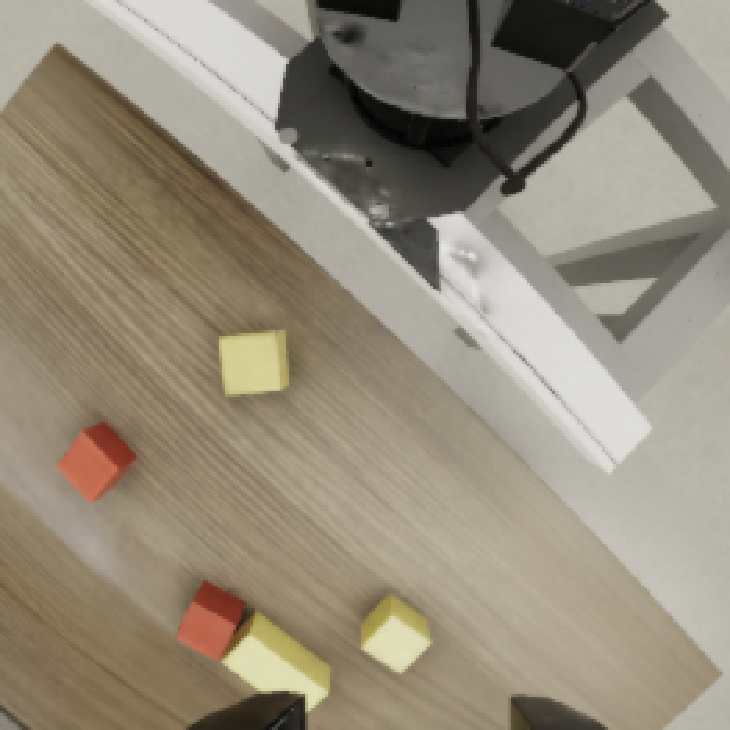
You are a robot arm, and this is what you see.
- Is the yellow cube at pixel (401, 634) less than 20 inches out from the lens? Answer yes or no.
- Yes
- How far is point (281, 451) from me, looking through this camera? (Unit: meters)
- 0.295 meters
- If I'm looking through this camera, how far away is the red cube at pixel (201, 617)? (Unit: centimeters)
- 27.4 centimeters
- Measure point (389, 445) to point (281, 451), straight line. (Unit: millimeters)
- 59 millimeters
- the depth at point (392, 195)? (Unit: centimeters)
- 28.8 centimeters
